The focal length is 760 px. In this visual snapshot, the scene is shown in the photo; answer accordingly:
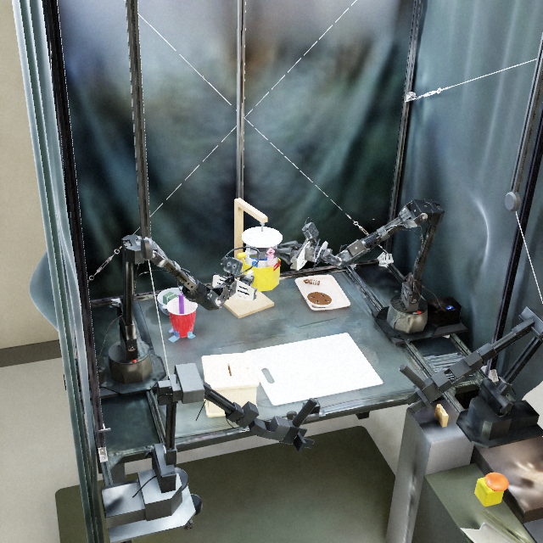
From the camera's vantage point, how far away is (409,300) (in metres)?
2.486

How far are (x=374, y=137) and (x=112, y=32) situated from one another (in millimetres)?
981

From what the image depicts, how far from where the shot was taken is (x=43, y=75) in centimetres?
154.5

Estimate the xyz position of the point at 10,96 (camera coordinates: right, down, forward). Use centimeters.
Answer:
(-101.9, -68.4, 296.7)

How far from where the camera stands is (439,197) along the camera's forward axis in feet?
8.466

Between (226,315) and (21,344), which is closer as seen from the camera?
(226,315)

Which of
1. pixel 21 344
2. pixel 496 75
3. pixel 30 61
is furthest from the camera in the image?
pixel 21 344

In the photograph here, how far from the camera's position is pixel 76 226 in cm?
167.8

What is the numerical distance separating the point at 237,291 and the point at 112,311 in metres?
0.511

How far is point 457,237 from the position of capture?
2.586 meters

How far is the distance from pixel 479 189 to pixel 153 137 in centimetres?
104.1

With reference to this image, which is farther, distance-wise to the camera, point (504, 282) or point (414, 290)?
point (414, 290)

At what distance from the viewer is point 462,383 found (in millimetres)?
2353

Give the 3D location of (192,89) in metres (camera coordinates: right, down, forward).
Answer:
(-0.251, -0.575, 2.401)

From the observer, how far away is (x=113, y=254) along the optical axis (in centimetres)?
258.2

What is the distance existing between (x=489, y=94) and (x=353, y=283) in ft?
2.958

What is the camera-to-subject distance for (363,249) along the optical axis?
2.364 m
